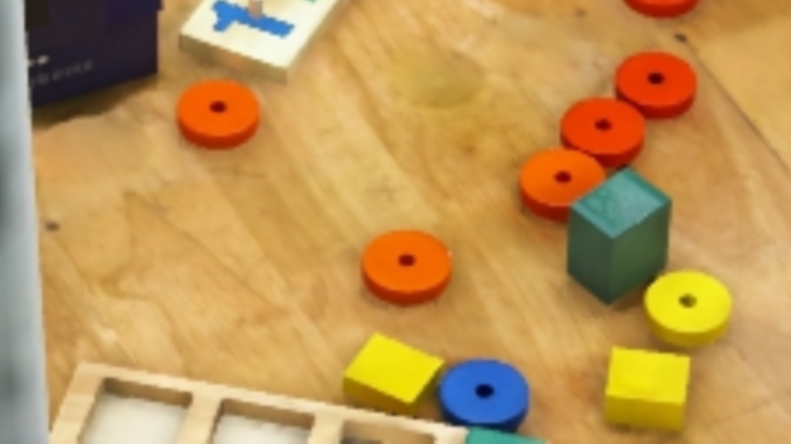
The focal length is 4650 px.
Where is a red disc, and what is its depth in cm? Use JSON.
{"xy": [656, 78], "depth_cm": 205.7}
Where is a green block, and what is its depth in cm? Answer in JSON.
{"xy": [607, 222], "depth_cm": 193.5}
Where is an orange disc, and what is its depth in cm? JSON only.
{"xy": [229, 117], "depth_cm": 202.4}
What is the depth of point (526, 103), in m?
2.05
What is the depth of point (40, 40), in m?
2.01
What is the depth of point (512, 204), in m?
2.00
